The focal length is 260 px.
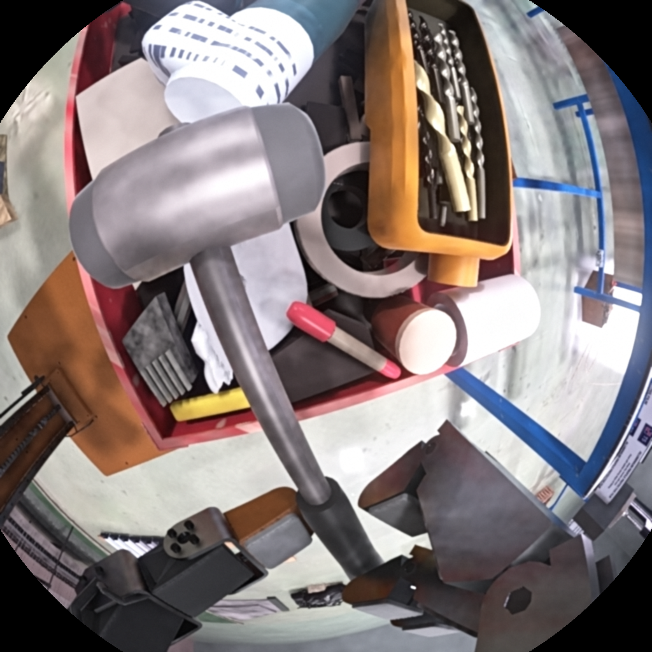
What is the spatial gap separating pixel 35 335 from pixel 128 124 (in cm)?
77.3

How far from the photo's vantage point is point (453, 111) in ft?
0.369

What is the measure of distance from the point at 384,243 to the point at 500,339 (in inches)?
4.33

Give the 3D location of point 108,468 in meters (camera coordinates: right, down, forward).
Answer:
(-0.717, 0.469, 0.573)

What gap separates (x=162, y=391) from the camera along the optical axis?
0.164 m

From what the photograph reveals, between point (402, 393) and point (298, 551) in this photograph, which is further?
point (402, 393)

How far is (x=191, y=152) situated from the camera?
0.035 meters

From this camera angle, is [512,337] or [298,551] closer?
[298,551]

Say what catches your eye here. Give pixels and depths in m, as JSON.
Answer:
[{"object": "grey ribbed block", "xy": [164, 377], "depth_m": 0.162}, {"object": "grey mallet", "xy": [169, 183], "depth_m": 0.036}, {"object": "small canister", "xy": [430, 328], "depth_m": 0.154}, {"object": "yellow bar", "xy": [207, 407], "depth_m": 0.186}]

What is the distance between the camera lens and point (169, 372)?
0.527 ft

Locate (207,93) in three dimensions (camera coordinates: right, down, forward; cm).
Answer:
(-5.4, -10.6, 7.9)

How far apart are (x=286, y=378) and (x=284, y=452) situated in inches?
4.64

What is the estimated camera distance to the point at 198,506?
107.6cm

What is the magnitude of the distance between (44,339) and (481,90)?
37.73 inches

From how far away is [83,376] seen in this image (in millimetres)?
484

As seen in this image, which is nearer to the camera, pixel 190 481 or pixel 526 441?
pixel 526 441

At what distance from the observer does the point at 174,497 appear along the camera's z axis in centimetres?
103.3

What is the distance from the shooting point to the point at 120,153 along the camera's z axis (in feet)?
0.349
